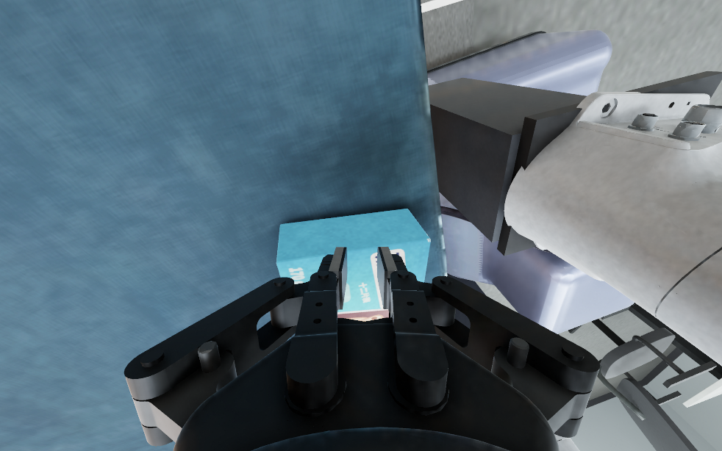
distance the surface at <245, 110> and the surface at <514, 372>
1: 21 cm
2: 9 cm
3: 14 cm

1

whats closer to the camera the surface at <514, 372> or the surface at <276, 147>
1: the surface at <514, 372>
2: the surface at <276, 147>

1

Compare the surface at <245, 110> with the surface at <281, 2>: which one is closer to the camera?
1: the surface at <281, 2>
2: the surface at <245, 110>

1

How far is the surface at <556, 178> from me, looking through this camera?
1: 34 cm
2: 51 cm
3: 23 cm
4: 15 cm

3

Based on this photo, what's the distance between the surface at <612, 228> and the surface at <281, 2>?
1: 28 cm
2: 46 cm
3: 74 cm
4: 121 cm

1

